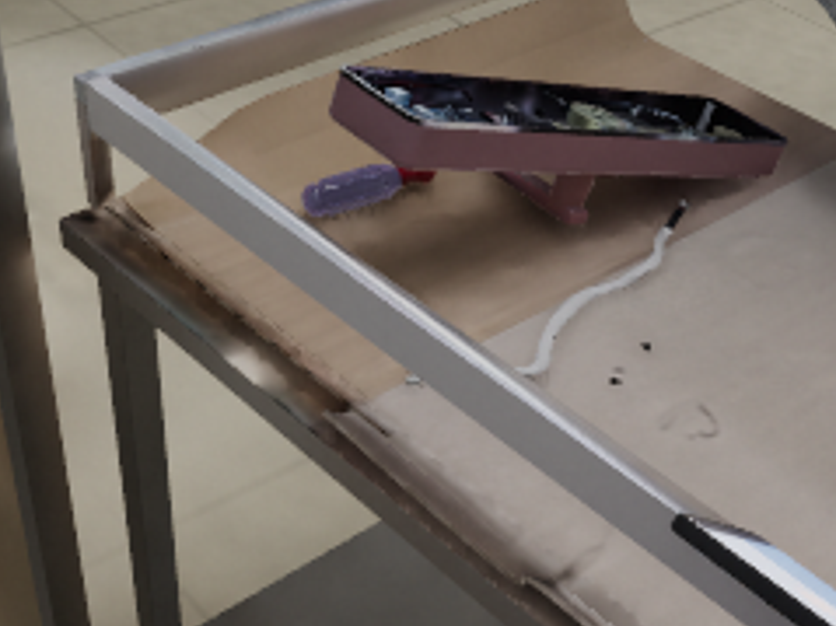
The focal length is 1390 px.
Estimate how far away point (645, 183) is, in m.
0.984
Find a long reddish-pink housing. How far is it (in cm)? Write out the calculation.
Position in the image: (610, 117)
Endpoints: (550, 212), (561, 83)
Span in pixels = sqrt((561 - 550)^2 + (212 - 83)^2) = 129 px
Physical span ≈ 8.6 cm
Distance from the camera = focal length * physical span / span in pixels = 1390 * 8.6 / 129 = 92.7 cm
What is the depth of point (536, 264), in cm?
90.4
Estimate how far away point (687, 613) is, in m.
0.684
